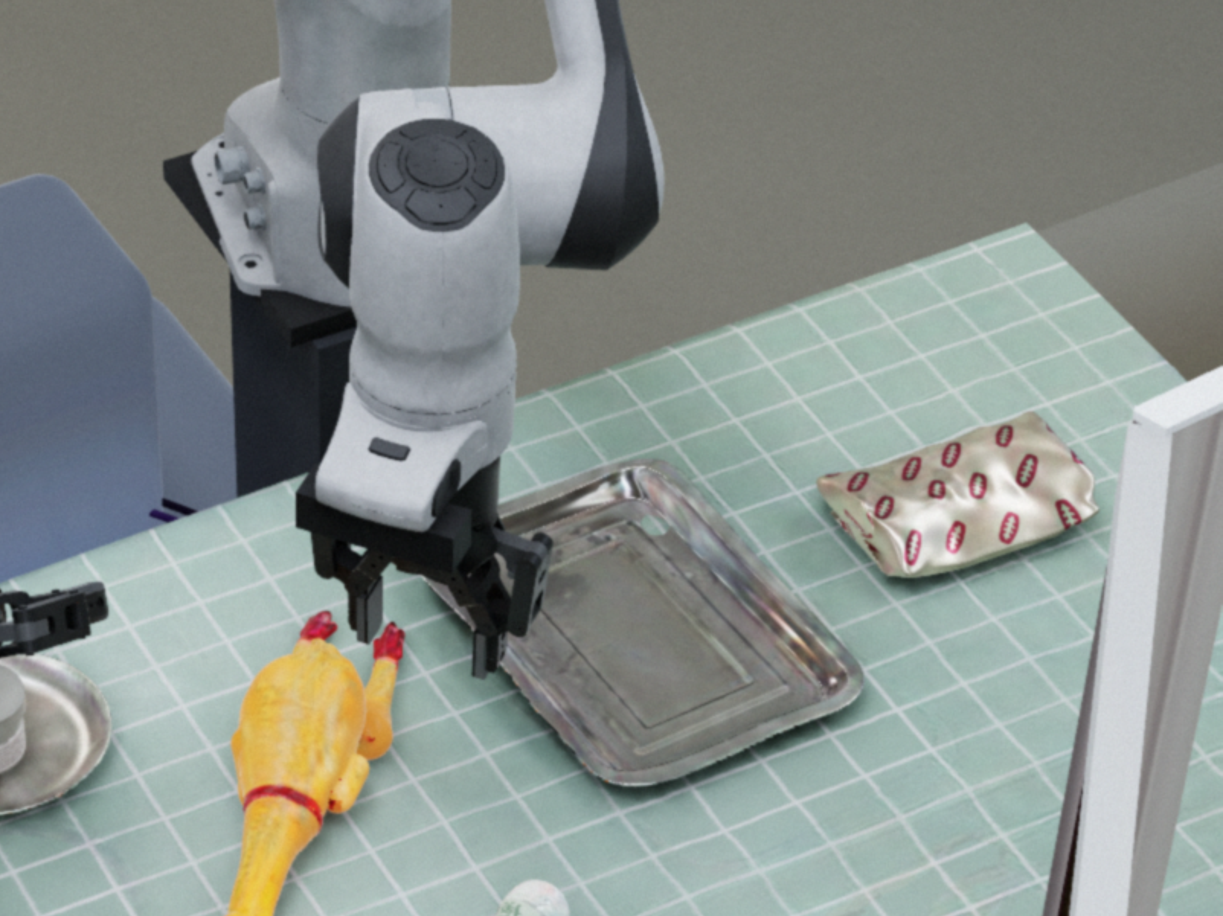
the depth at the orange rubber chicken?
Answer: 2.20 m
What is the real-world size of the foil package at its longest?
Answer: 0.16 m
